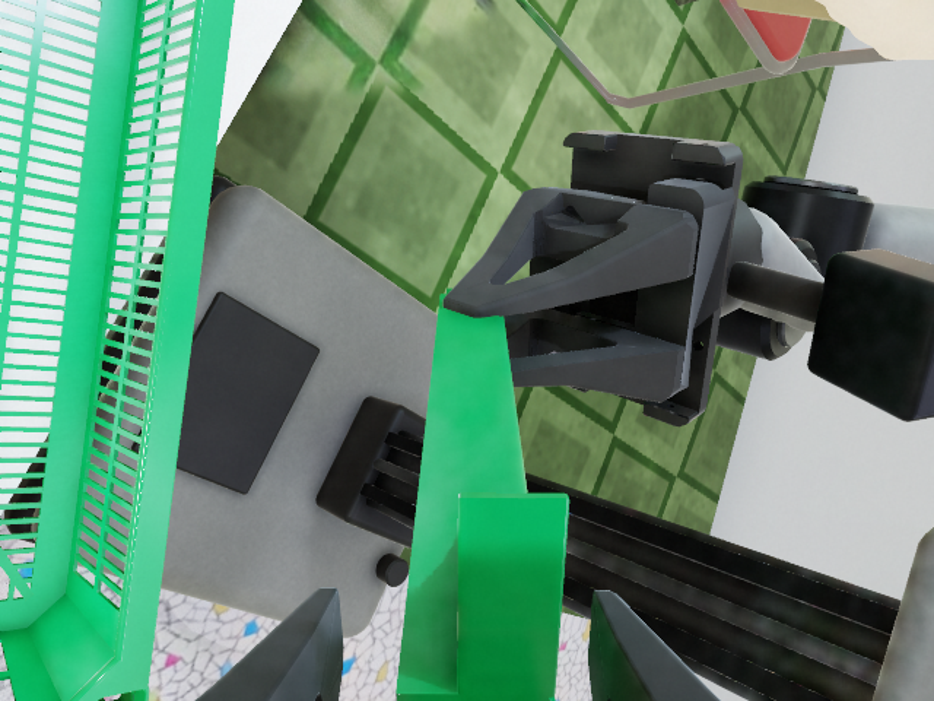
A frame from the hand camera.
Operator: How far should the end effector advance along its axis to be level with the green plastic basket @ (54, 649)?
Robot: Around 12 cm to go.
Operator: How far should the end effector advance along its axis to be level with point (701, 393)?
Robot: Around 16 cm to go.
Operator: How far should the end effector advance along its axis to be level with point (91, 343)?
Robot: Around 17 cm to go.
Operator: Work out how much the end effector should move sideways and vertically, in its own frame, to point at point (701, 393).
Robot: In the end effector's frame, pointing the fingers straight at point (701, 393) calls for a shift of 8 cm to the right and 4 cm down.
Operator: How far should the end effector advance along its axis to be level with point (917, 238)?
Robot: Around 28 cm to go.
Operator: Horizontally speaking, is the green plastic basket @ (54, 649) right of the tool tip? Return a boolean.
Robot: False
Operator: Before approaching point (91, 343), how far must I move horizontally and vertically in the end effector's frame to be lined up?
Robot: Move 15 cm to the left and 3 cm down.
